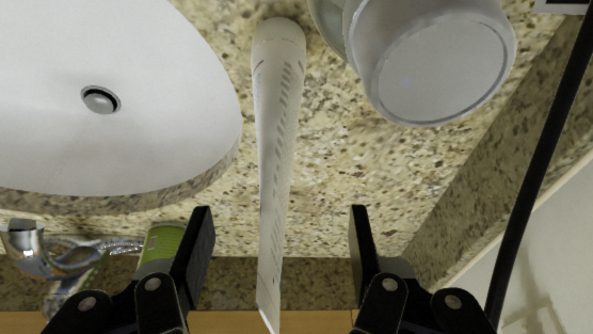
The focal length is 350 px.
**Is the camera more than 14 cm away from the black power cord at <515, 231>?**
yes

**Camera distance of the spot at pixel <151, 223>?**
~45.1 cm

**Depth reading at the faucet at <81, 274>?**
~43.2 cm

